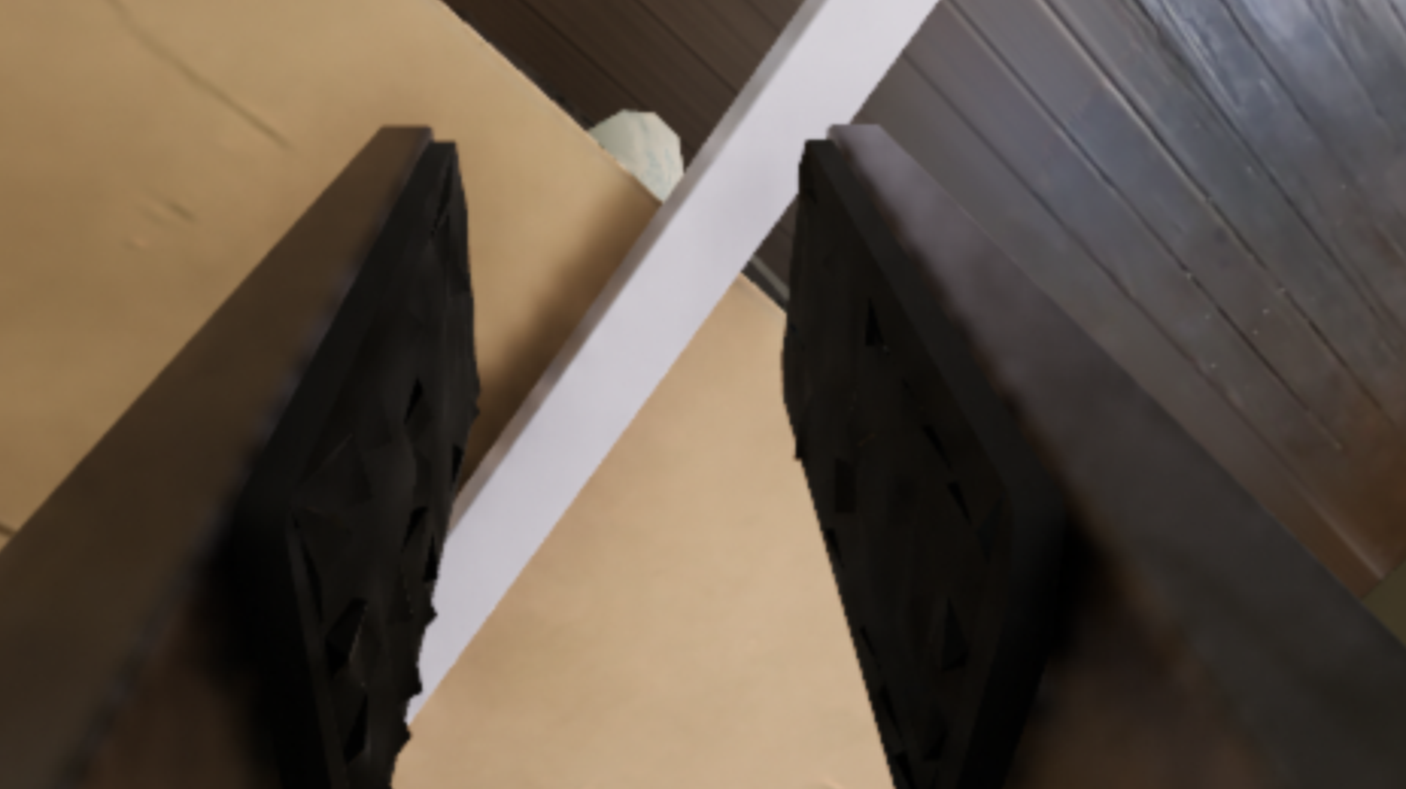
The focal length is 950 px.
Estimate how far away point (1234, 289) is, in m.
1.133
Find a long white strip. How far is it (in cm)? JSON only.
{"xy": [866, 25], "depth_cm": 9.7}
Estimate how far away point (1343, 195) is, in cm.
111.6
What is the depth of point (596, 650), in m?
0.126
